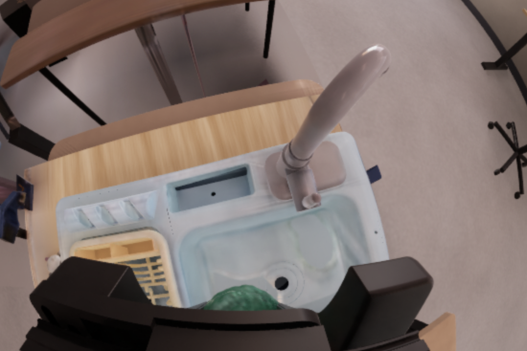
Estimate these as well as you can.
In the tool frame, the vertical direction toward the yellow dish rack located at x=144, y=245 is down.
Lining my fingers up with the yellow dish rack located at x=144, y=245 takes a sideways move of 119 mm left.
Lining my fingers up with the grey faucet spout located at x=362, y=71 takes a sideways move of 65 mm right.
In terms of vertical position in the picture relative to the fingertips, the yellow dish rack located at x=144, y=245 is further up.
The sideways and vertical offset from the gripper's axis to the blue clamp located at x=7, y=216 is 386 mm left and 33 mm down.
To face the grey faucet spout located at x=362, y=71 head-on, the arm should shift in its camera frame up.
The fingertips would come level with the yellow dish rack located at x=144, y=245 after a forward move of 127 mm.
